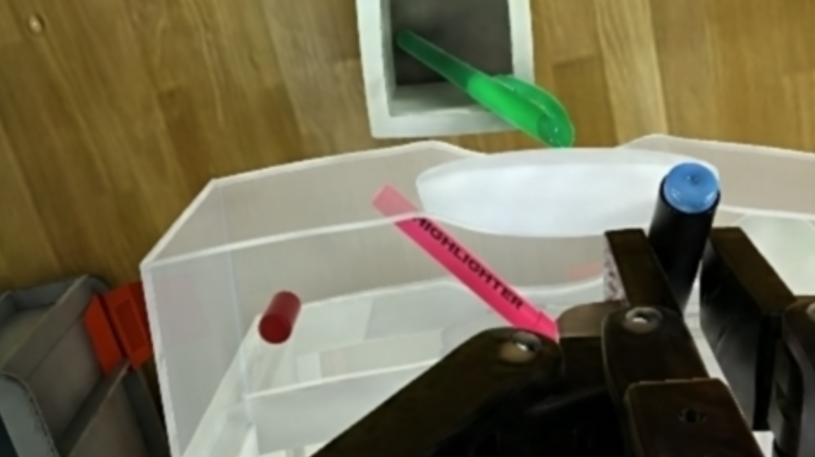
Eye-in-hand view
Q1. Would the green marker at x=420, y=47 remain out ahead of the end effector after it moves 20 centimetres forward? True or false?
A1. True

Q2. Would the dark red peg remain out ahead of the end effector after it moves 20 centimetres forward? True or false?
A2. False

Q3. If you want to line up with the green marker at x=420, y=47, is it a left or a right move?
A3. Left

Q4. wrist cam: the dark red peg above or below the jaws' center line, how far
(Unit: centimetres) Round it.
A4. 7 centimetres down

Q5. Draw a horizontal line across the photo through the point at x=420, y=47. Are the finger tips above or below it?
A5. Below

